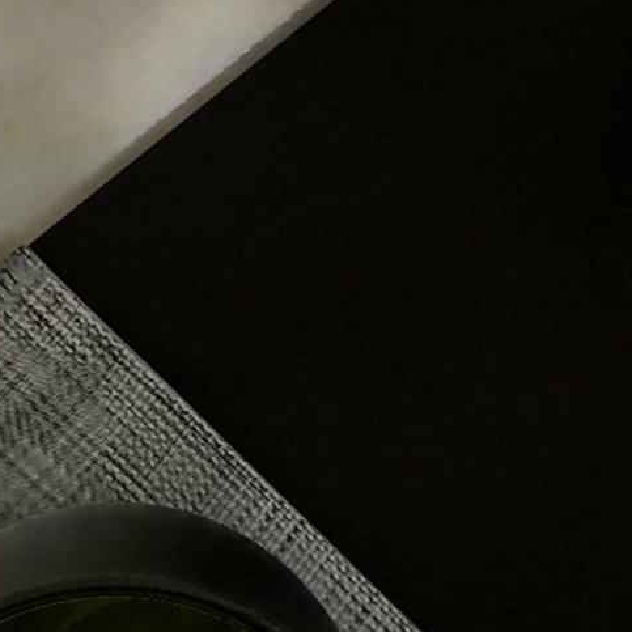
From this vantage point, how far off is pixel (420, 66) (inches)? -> 11.5
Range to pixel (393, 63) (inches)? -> 11.5
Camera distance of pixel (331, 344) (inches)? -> 10.8
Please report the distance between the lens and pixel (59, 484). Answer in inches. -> 10.0
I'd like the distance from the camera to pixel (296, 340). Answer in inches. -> 10.8
